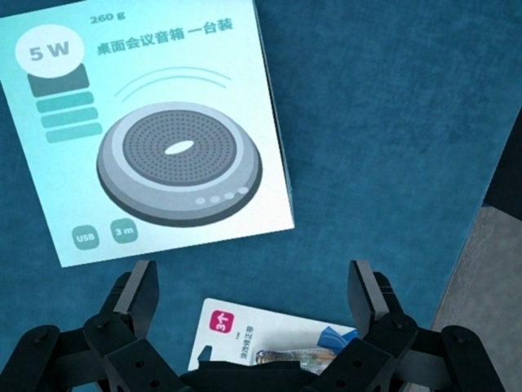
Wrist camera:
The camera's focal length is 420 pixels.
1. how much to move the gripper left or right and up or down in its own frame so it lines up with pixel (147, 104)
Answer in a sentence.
In the gripper's frame, pointing the fingers straight at pixel (147, 104) calls for a shift of 6.7 centimeters left and 5.6 centimeters up.
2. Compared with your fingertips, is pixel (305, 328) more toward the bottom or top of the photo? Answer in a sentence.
Pixel (305, 328) is nearer the bottom of the photo than the fingertips.
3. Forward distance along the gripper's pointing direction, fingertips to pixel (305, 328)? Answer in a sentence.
The approach depth from the fingertips to pixel (305, 328) is about 15.3 centimeters.
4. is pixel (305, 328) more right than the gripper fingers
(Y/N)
Y
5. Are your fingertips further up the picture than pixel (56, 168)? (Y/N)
N.
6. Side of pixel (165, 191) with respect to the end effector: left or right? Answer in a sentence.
Relative to the end effector, pixel (165, 191) falls on the left.
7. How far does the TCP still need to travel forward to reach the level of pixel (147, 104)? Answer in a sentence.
Counting only the direction the gripper points, pixel (147, 104) is ahead of the jaw tips by 9.9 centimeters.
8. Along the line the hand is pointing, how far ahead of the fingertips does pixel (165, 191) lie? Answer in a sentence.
The approach-axis offset between the TCP and pixel (165, 191) is 9.0 centimeters.
